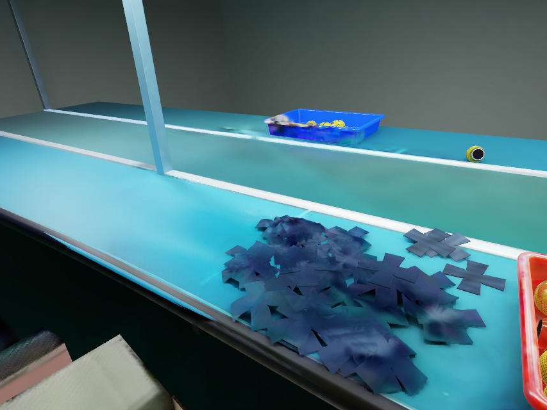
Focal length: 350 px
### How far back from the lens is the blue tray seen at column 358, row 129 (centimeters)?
Around 139.1 centimeters

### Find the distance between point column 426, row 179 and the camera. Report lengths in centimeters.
Around 105.7 centimeters

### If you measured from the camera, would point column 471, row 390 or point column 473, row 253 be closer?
Point column 471, row 390

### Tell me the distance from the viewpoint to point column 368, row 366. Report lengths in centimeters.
Around 45.6 centimeters

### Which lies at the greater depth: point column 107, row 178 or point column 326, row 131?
Point column 326, row 131

